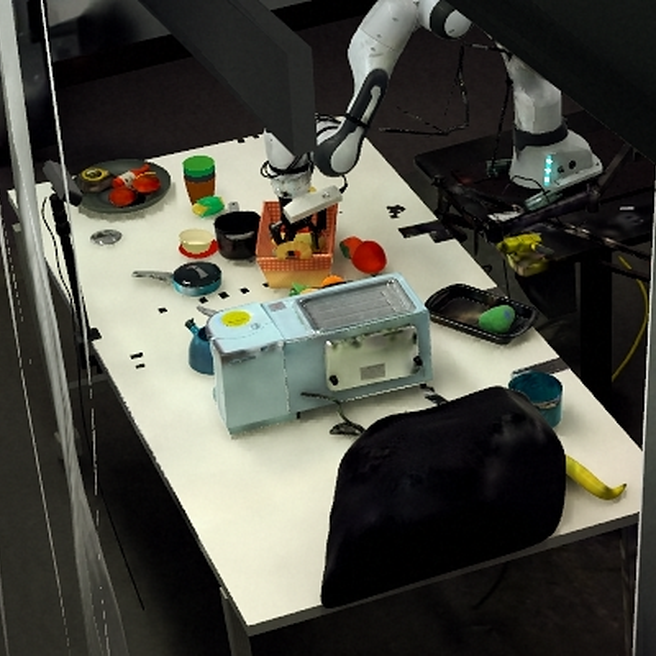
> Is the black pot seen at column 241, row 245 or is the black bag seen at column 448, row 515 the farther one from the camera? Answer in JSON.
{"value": "black pot"}
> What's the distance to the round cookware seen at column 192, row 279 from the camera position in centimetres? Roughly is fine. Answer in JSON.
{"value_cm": 508}
